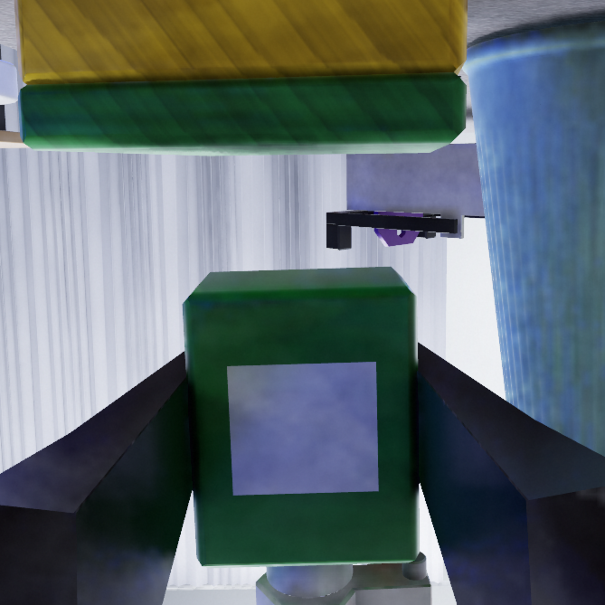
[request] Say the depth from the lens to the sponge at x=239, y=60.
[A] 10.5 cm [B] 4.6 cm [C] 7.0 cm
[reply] C
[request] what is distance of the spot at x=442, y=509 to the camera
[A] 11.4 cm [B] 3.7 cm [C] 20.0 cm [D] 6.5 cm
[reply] A
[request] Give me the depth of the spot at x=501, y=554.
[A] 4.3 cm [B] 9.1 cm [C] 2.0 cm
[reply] B
